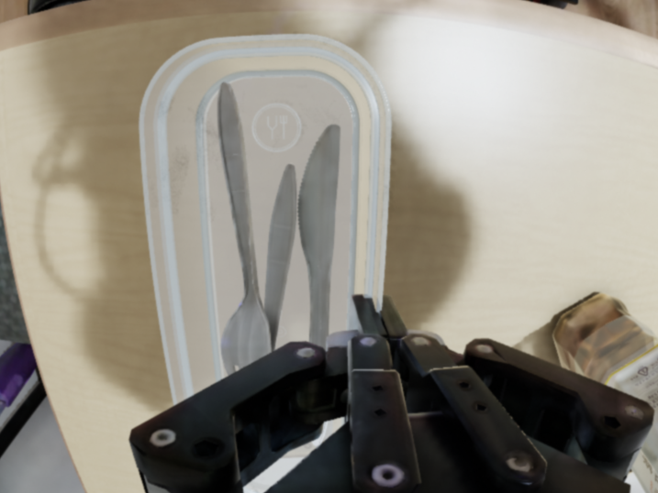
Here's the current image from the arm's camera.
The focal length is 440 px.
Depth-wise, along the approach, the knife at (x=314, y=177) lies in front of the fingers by 0.025 m.
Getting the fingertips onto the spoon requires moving 0.035 m to the left, 0.012 m up and 0.024 m forward.
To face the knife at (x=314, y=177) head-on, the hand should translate 0.021 m to the left and 0.052 m up.
